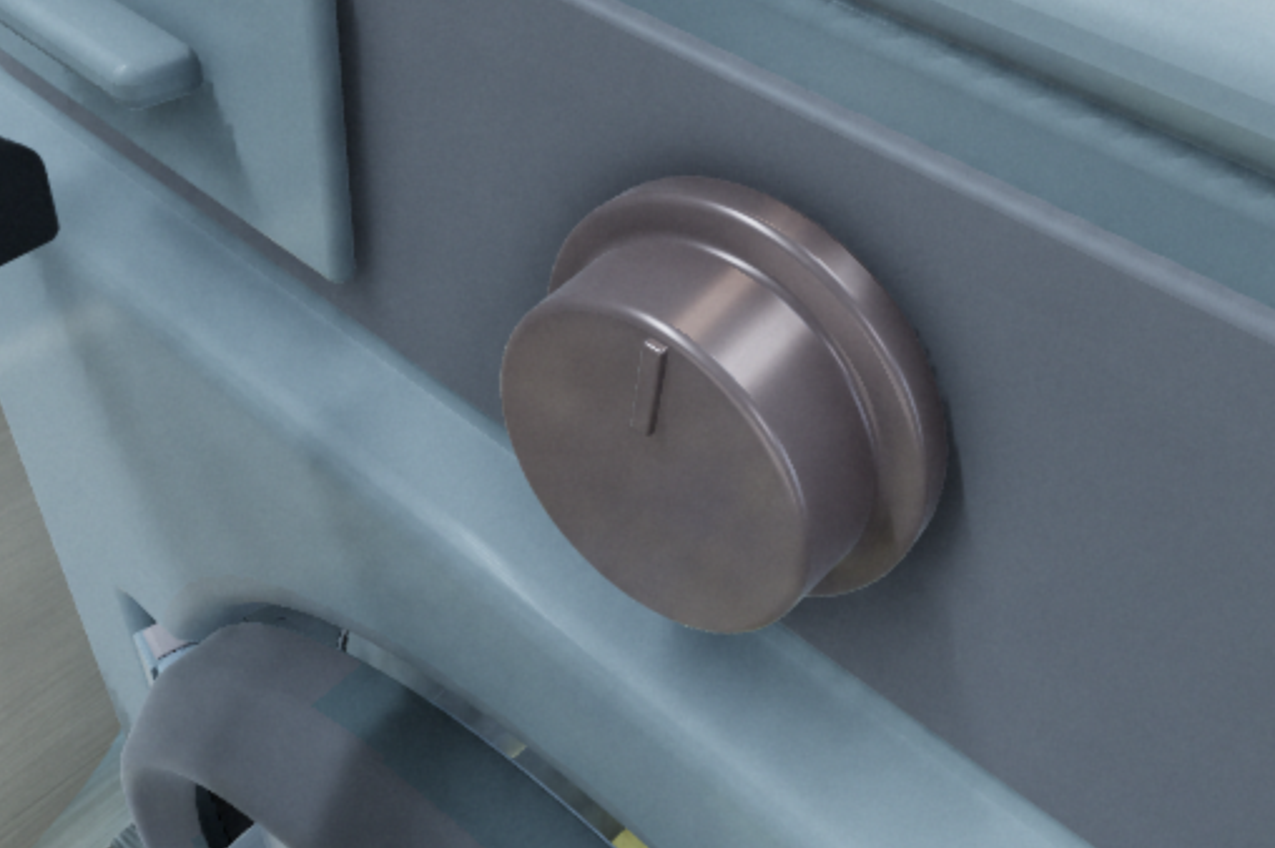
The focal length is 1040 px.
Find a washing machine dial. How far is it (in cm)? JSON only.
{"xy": [814, 425], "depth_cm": 9.2}
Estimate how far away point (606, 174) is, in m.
0.113
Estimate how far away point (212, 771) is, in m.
0.180
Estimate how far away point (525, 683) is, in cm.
14.6
